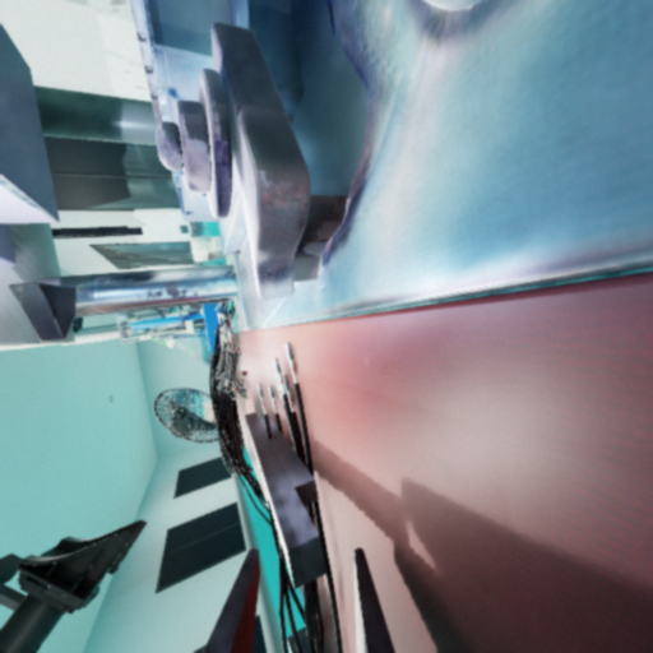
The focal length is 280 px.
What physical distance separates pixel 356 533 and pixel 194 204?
0.254 m

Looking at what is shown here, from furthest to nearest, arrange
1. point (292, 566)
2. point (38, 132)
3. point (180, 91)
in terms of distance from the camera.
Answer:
point (38, 132) → point (180, 91) → point (292, 566)

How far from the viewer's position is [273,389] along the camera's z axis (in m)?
0.233

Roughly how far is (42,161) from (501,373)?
1.075ft

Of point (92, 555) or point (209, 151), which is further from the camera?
point (92, 555)

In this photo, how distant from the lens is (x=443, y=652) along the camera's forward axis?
7.7 centimetres

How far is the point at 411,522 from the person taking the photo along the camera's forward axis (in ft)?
0.265

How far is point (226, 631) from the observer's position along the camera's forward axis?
0.235 ft

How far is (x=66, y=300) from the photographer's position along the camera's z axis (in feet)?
0.840

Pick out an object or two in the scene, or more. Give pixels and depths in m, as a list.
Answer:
- black cable (333, 603): 0.154 m
- stepped round discs (207, 135): 0.084 m

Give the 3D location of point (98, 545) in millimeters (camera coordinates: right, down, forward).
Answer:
(-330, 317, 404)

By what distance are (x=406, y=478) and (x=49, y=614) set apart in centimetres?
60.6

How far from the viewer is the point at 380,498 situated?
95 mm

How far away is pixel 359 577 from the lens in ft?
0.278

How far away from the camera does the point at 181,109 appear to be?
82mm

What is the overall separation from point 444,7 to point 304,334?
0.372 ft

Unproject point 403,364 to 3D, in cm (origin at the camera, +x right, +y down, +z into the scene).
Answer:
(2.0, 1.0, 7.2)

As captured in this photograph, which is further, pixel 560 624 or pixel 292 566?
pixel 292 566
